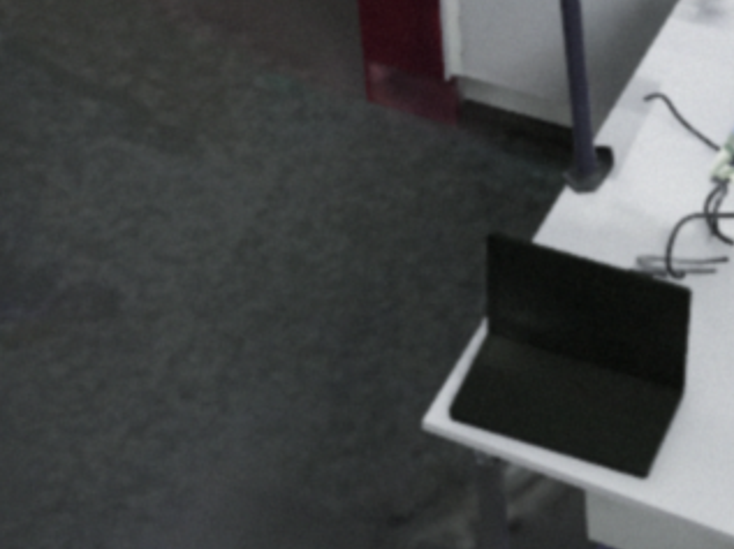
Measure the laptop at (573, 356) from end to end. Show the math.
True span ≈ 27.3 cm
Opposite edges: (486, 331), (685, 388)
Span in the image = sqrt((685 - 486)^2 + (388 - 331)^2) = 207 px
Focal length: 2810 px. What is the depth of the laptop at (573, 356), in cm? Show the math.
Depth = focal length * true span / span in the image = 2810 * 27.3 / 207 = 370.6 cm
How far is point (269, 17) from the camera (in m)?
5.09
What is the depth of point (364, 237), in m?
4.75
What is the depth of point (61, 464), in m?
4.44
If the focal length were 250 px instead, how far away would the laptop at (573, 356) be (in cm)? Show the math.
Depth = focal length * true span / span in the image = 250 * 27.3 / 207 = 33.0 cm
